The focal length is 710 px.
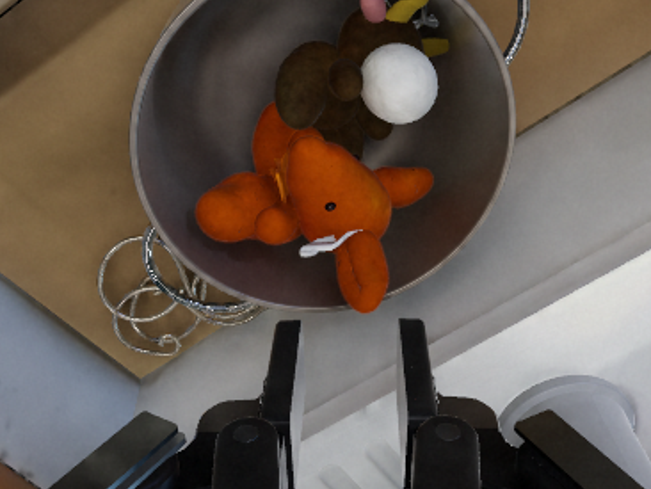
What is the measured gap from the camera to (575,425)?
0.205 meters

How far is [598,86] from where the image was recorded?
0.948ft

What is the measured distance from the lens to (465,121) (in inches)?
10.04

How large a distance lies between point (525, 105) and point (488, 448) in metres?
0.187

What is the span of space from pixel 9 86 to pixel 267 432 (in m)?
0.180

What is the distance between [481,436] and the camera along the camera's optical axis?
0.137 metres

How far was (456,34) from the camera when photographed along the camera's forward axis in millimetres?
240

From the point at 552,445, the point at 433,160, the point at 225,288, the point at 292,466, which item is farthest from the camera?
the point at 433,160

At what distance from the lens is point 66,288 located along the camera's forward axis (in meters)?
0.299

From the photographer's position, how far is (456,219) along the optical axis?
0.246 m

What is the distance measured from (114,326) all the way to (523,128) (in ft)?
0.628

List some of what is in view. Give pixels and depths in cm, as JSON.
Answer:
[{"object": "brown white toy", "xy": [331, 98], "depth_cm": 23.8}, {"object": "orange red toy", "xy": [308, 164], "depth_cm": 22.6}]

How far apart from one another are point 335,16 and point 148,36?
65mm

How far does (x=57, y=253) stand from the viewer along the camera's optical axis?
289 mm

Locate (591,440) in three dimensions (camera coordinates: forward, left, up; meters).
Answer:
(0.199, -0.077, -0.057)

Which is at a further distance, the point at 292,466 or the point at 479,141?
the point at 479,141

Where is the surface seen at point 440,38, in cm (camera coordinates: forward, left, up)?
(25.2, -4.1, 7.3)
